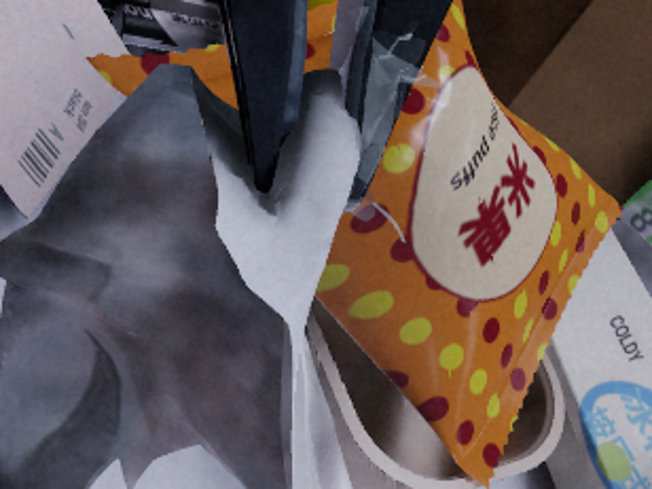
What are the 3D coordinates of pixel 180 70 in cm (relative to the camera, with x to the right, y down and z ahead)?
(-2.0, -2.5, 17.2)

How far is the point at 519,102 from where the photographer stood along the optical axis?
0.566 metres

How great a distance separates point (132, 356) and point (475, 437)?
0.212m

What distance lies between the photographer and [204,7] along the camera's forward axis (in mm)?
587

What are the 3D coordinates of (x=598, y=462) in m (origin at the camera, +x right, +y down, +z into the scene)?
(0.119, 0.096, 0.502)

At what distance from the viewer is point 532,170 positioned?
0.437m

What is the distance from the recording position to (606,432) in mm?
511

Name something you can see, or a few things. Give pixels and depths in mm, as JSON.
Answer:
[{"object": "tissue", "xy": [159, 231], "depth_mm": 206}]

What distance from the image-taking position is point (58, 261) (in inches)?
8.96

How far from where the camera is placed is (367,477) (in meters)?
0.449

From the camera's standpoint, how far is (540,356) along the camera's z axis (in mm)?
465

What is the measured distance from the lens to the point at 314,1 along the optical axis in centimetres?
53.9
